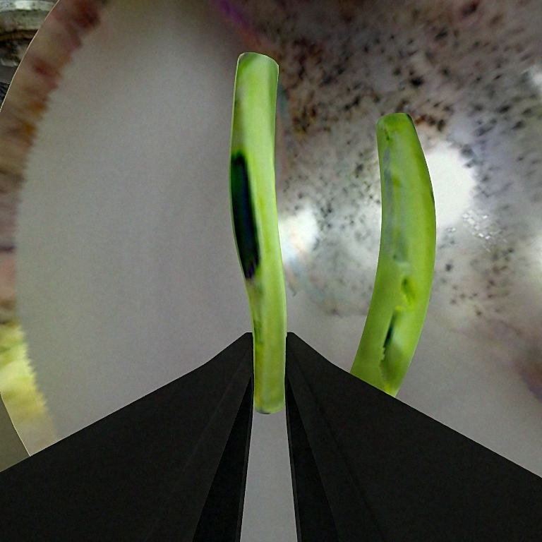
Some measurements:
[request] Give an estimate of the distance between the green stalk located at x=251, y=217 and point x=286, y=432. Tell me briefly.
[reply] My estimate is 92 millimeters.
[request] Next, the distance between point x=278, y=493 and point x=101, y=324. Tell me briefly.
[reply] Looks like 78 millimeters.
[request] Estimate, in the real 3D scene, the distance from point x=106, y=386 to point x=316, y=148. Tell me briefly.
[reply] Best guess: 116 millimeters.
[request] The green stalk located at x=251, y=217 — depth? Tell me briefly.
[reply] The depth is 65 millimeters.
[request] Is point x=316, y=148 located more distant from the camera compared to point x=288, y=392? True or false?
[reply] true
